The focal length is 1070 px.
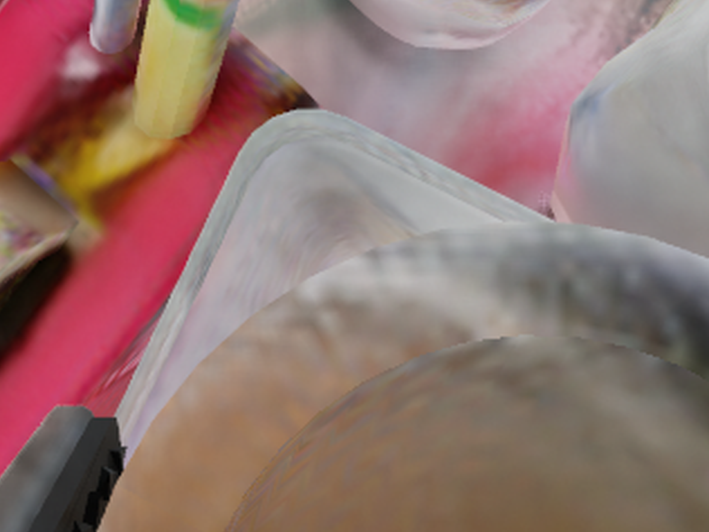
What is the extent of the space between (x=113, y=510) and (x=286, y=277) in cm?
17.4

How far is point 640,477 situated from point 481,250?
0.019 m

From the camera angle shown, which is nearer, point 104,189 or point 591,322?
point 591,322

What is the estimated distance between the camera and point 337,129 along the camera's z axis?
0.648ft

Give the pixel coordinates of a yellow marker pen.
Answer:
[176, 95]

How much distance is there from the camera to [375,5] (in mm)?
297

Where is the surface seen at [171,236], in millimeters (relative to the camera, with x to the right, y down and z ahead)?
(-38, -6, 223)

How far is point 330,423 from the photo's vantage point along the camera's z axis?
7.2cm

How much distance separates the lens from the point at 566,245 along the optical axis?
0.076m

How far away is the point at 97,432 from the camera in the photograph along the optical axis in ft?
0.306

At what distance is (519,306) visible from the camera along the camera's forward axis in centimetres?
7.4

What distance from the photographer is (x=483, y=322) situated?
7.3 cm

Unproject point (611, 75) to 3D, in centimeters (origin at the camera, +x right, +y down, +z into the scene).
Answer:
(6.2, -4.6, 25.8)

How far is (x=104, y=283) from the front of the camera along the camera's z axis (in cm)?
22.7

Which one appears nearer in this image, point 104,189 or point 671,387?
point 671,387
